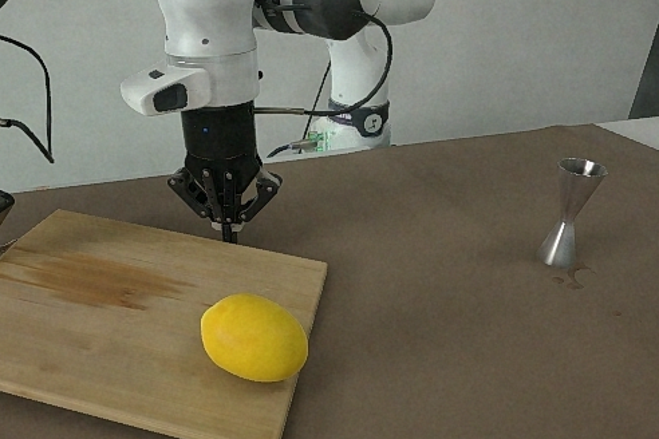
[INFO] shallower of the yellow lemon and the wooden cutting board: The yellow lemon.
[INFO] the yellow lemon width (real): 0.062 m.
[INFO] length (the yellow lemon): 0.089 m.
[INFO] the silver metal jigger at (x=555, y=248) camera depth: 0.580 m.
